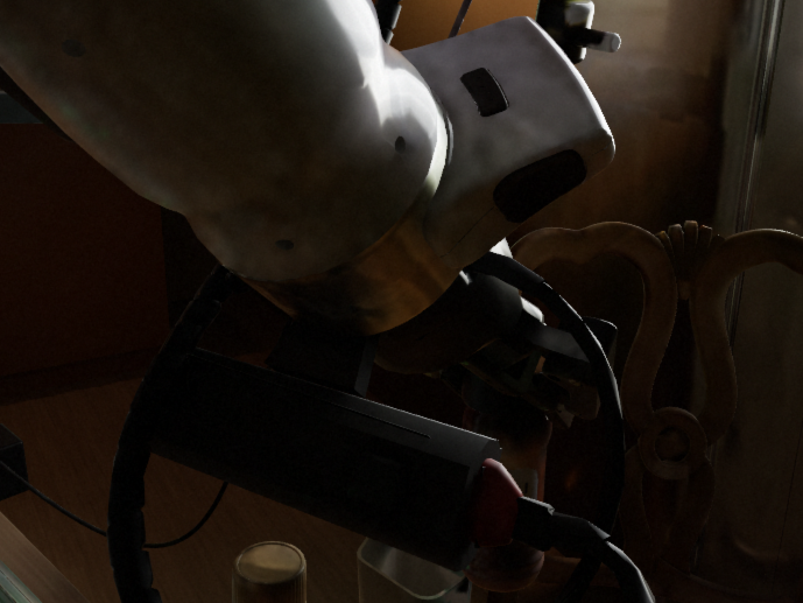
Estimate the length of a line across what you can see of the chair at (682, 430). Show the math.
Actual span ≈ 45.4 cm
Opposite edges: (656, 595), (715, 233)
Apparent span = √((715 − 656)² + (595 − 233)²) = 367 px
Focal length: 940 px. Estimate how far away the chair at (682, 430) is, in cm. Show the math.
Distance = focal length × actual span / apparent span = 940 × 45.4 / 367 = 116.3 cm
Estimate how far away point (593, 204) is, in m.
1.762
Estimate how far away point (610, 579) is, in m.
1.179
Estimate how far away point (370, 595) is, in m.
1.475
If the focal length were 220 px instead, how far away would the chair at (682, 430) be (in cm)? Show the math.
Distance = focal length × actual span / apparent span = 220 × 45.4 / 367 = 27.2 cm
